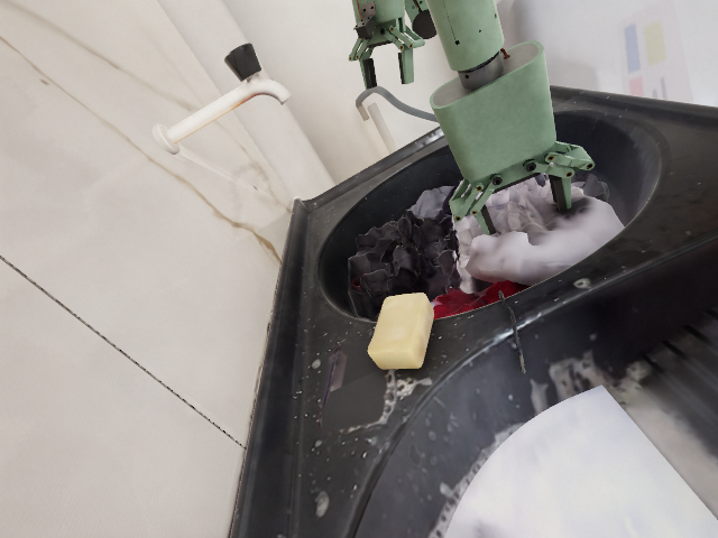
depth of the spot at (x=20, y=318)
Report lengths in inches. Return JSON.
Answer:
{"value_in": 7.6}
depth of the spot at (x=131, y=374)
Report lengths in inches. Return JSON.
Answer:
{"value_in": 9.3}
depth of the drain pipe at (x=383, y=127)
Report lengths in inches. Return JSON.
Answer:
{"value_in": 57.1}
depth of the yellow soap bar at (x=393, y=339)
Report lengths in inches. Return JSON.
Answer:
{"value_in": 12.7}
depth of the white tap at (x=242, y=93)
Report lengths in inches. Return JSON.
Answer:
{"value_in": 15.9}
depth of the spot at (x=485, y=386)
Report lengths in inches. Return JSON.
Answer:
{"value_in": 12.4}
